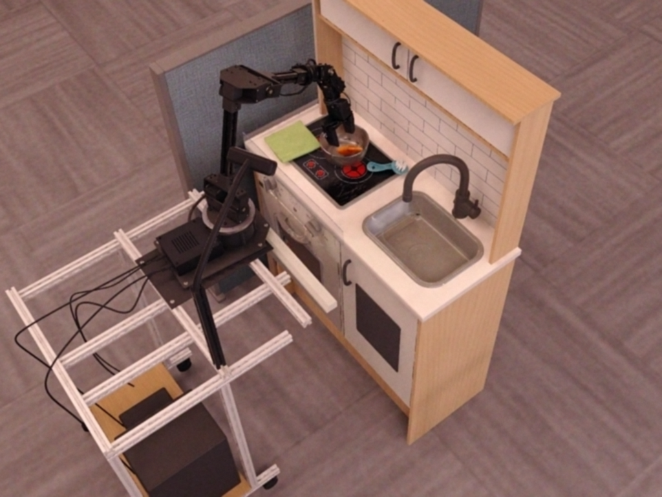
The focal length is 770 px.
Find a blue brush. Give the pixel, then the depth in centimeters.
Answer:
(395, 165), 179.5 centimeters

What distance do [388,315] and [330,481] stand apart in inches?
22.04

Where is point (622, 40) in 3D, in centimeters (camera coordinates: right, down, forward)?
(117.4, -83.8, 310.4)

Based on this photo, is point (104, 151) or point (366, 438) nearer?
point (366, 438)

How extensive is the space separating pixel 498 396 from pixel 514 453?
16.9 cm

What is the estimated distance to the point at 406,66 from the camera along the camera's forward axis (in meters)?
1.540

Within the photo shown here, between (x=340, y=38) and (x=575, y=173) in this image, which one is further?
(x=575, y=173)

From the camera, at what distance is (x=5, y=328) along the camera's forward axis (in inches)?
92.45

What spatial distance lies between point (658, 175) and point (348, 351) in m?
1.265

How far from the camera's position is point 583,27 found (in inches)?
124.66

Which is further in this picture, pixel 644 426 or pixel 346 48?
pixel 644 426

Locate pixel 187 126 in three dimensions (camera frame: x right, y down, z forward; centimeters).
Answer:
(-34.7, -29.4, 185.6)

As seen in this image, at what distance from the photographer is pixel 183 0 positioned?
338.9cm

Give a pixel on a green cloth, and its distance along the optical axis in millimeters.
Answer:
(282,140), 1874 millimeters

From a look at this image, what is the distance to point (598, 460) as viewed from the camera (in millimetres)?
2021

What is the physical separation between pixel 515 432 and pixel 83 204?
1.605 meters

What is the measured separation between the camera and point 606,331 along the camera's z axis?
2.264 m

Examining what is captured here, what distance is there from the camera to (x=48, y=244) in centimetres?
254.8

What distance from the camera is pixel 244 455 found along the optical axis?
5.838 ft
